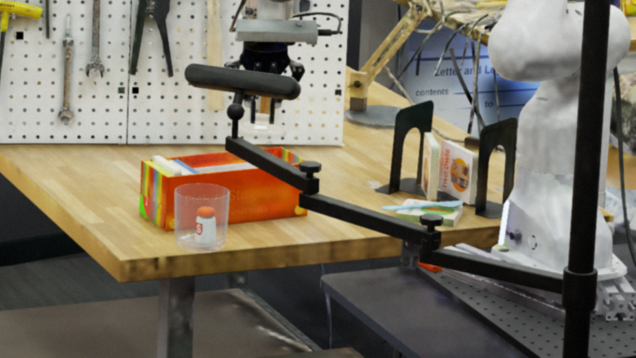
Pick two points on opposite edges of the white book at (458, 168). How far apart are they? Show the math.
Actual span ≈ 9.2 cm
Edge pixels: (456, 197), (460, 145)
Apparent span = √((460 - 456)² + (197 - 145)²) = 52 px
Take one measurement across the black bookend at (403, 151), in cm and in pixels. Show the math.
Actual span ≈ 15.7 cm
Edge pixels: (400, 191), (407, 107)
Apparent span = √((407 - 400)² + (191 - 107)²) = 84 px
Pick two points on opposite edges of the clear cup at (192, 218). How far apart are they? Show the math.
Actual span ≈ 8.7 cm
Edge pixels: (174, 218), (228, 218)
Apparent span = 228 - 174 = 54 px
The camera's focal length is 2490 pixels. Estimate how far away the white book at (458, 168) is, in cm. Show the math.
Depth = focal length × actual span / apparent span = 2490 × 9.2 / 52 = 440.5 cm
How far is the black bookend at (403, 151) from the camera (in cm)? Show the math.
Depth = focal length × actual span / apparent span = 2490 × 15.7 / 84 = 465.4 cm
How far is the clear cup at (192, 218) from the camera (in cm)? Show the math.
Depth = focal length × actual span / apparent span = 2490 × 8.7 / 54 = 401.2 cm
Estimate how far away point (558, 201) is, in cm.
377.2
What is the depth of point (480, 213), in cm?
427.4
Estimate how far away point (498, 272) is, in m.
3.27
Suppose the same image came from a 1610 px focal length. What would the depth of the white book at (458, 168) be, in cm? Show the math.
Depth = focal length × actual span / apparent span = 1610 × 9.2 / 52 = 284.8 cm
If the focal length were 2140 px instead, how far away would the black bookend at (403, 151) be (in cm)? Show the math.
Depth = focal length × actual span / apparent span = 2140 × 15.7 / 84 = 400.0 cm
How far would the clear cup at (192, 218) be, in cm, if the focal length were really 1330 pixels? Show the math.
Depth = focal length × actual span / apparent span = 1330 × 8.7 / 54 = 214.3 cm
